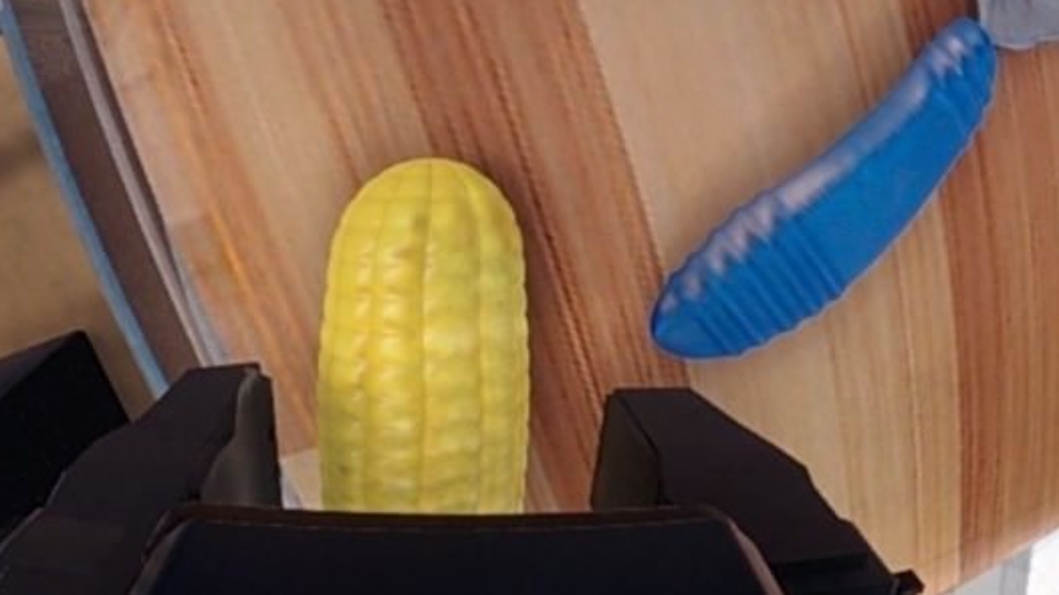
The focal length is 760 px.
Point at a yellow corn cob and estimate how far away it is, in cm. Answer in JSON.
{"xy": [444, 329], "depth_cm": 9.7}
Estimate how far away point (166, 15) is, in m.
0.115
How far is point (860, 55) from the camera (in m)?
0.118
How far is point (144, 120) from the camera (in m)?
0.119
